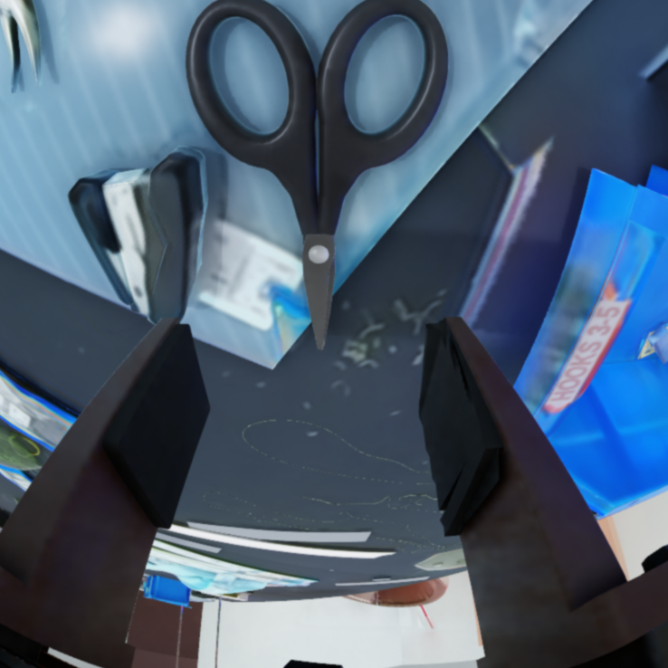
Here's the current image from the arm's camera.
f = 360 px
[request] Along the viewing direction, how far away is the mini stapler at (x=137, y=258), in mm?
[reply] 98 millimetres
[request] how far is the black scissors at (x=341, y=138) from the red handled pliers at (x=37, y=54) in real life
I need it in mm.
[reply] 99 millimetres
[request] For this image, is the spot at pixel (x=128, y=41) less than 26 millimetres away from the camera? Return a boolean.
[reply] false
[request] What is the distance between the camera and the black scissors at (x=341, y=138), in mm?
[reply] 83 millimetres
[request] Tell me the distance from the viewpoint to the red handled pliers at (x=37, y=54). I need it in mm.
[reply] 55 millimetres
